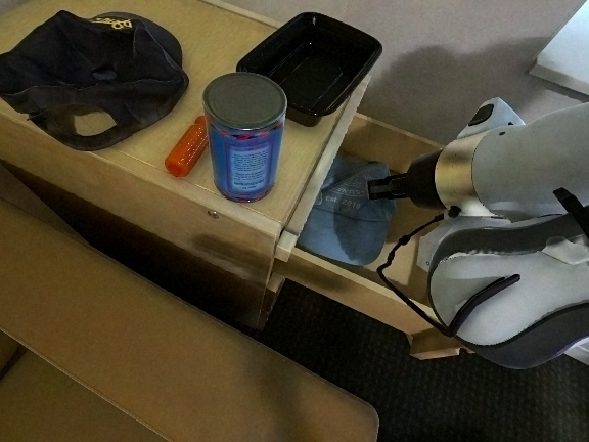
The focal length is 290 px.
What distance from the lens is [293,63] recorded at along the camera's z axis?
18.71 inches

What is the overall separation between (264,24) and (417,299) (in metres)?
0.55

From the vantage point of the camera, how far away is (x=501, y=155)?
0.26 m

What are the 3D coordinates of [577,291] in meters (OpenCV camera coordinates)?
(0.148, 0.037, 0.163)

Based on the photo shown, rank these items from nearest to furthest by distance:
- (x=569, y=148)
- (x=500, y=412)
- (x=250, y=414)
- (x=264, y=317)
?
(x=569, y=148)
(x=250, y=414)
(x=264, y=317)
(x=500, y=412)

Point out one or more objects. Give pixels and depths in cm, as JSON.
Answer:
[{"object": "black tray", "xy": [309, 83], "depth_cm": 45.3}, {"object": "dark cap", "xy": [85, 70], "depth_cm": 37.0}, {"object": "blue can", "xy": [253, 126], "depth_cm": 24.0}, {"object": "orange cylinder", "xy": [179, 165], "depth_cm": 31.3}]

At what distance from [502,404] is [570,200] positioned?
1.13m

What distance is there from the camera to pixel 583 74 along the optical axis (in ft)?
1.63

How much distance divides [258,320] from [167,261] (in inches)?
11.62

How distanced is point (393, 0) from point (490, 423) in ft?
3.87

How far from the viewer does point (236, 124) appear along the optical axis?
24.0cm

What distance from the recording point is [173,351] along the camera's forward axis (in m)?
0.28

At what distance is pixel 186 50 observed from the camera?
1.495ft

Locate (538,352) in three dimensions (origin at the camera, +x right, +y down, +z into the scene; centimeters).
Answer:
(14.7, 8.0, 18.6)

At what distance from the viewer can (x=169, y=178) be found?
33.2 cm

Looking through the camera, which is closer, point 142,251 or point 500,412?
point 142,251

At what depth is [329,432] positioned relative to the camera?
27.0 cm

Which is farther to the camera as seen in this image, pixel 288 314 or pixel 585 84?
pixel 288 314
